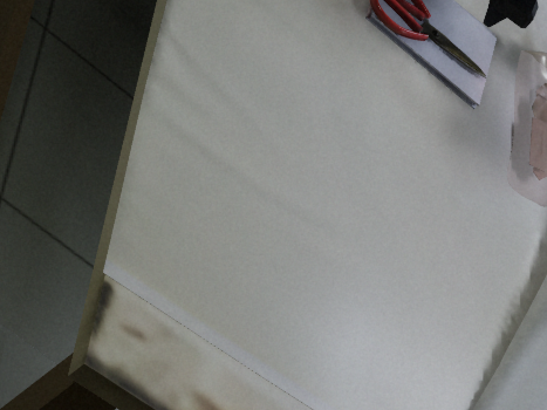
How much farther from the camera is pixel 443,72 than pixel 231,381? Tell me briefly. By about 2.0ft.
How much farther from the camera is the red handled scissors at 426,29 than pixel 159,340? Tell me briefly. By about 2.2ft.
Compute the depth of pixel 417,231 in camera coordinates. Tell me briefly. 12.0ft from the camera.
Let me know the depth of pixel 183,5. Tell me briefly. 11.7ft.
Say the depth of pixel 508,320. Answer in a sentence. The depth is 12.1ft.
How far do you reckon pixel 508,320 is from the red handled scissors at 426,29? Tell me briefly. Roughly 1.4ft in a straight line.
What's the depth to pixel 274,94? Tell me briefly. Looks like 11.8ft.
